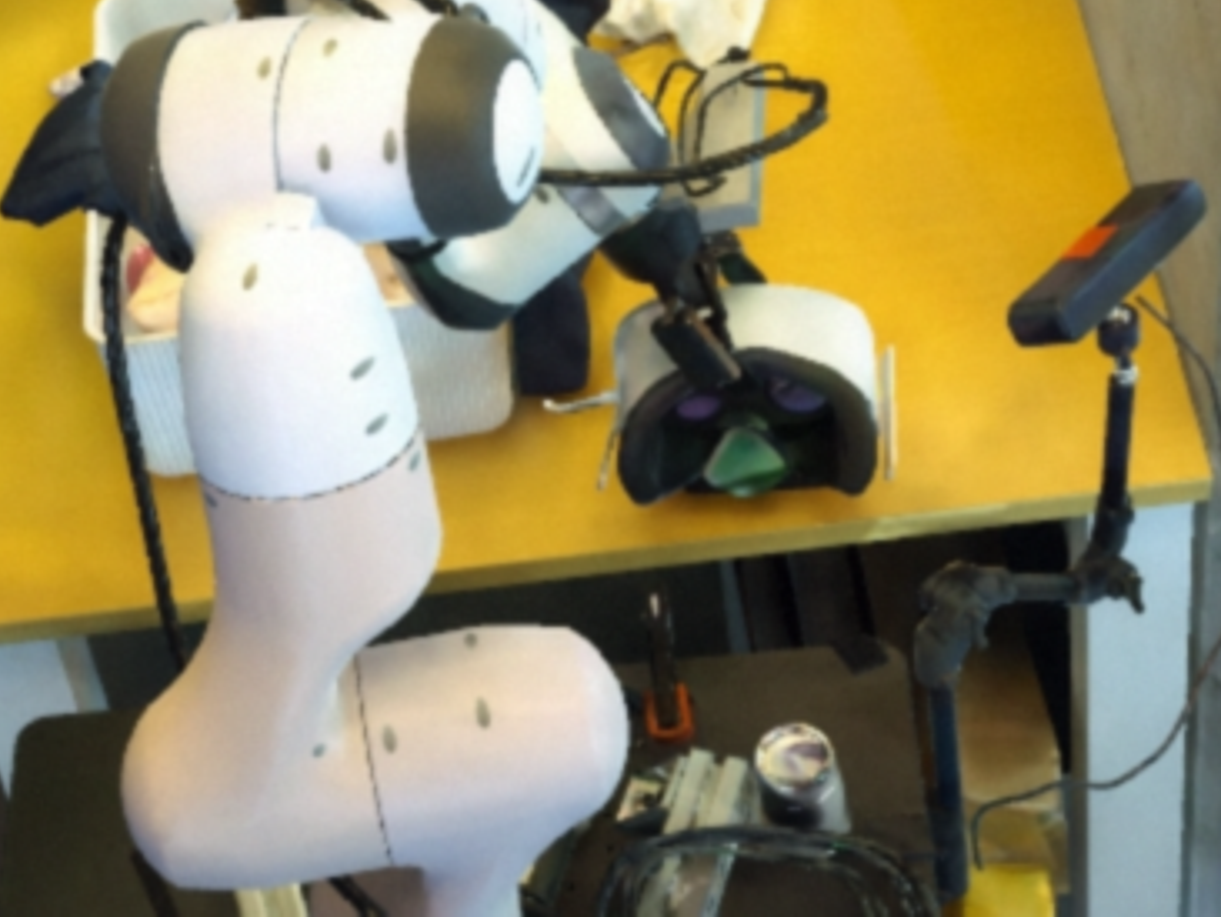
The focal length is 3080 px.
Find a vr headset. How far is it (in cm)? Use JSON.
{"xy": [832, 435], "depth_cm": 209.5}
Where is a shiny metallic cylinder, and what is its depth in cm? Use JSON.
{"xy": [795, 785], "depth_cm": 190.2}
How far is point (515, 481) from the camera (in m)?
2.197
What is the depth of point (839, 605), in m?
2.608
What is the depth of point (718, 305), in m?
2.019
